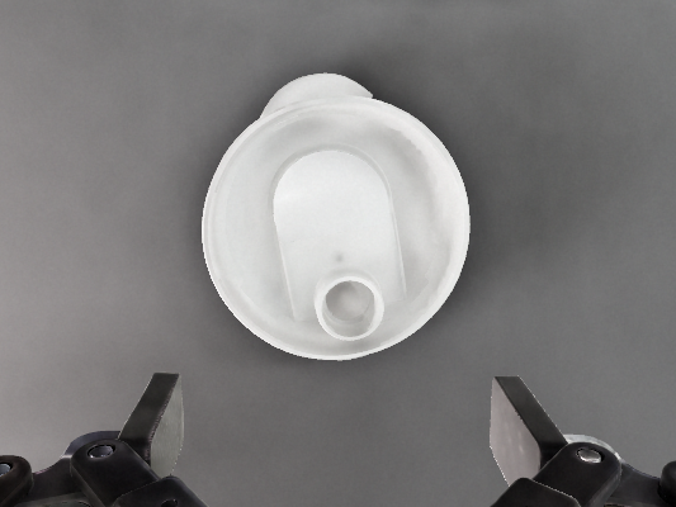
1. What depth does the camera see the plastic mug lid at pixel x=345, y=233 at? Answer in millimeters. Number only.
214
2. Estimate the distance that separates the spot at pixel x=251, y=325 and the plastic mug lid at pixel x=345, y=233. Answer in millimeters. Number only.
43
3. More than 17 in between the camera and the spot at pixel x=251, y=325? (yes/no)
No.
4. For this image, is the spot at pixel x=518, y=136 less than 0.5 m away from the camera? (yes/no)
Yes.
